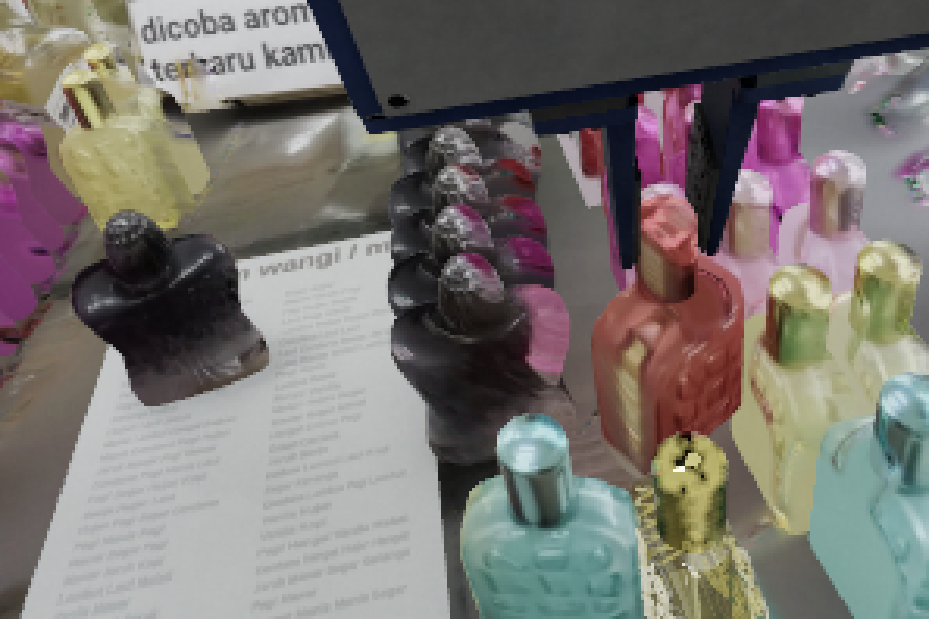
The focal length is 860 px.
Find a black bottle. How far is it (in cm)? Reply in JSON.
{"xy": [154, 332], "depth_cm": 41.5}
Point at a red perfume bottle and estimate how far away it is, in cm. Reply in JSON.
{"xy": [686, 307], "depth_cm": 29.8}
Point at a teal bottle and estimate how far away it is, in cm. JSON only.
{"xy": [927, 545], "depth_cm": 25.8}
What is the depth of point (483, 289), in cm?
33.2
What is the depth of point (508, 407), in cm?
37.2
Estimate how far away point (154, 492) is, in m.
0.400
